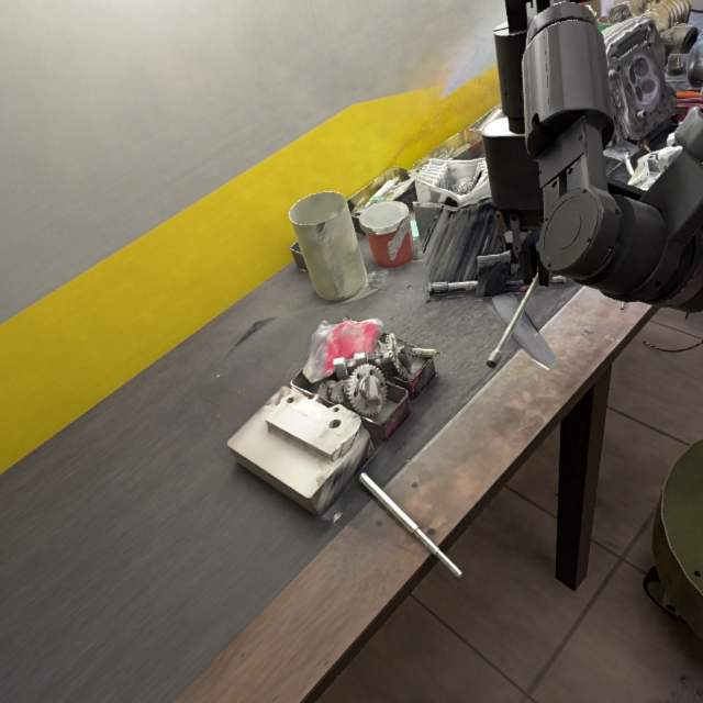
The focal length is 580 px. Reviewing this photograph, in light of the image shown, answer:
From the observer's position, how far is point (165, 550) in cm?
72.7

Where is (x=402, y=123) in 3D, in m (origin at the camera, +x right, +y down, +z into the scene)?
(0.104, -0.462, 1.175)

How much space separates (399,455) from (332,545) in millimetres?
144

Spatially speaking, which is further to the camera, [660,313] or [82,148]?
[660,313]

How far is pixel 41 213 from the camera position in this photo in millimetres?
783

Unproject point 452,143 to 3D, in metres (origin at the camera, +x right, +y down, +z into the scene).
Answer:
(0.218, -0.452, 1.258)

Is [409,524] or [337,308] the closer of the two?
[409,524]

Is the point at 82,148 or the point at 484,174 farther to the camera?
the point at 484,174

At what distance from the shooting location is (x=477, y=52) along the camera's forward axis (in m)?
1.241

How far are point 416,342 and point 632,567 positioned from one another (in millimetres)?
1111

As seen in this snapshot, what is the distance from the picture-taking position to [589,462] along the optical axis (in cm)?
114.1

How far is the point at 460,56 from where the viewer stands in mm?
1212

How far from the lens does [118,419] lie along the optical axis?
36.14 inches

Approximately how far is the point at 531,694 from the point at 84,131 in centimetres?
151.8

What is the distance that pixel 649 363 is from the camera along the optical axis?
201.6 centimetres

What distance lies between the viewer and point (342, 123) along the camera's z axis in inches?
42.12

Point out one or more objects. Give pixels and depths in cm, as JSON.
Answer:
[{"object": "grey strip", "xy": [540, 352], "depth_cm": 81.0}, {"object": "silver steel punch rod", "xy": [458, 573], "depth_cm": 61.3}, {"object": "silver metal block", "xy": [293, 464], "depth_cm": 72.4}]

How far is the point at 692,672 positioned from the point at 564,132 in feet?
4.760
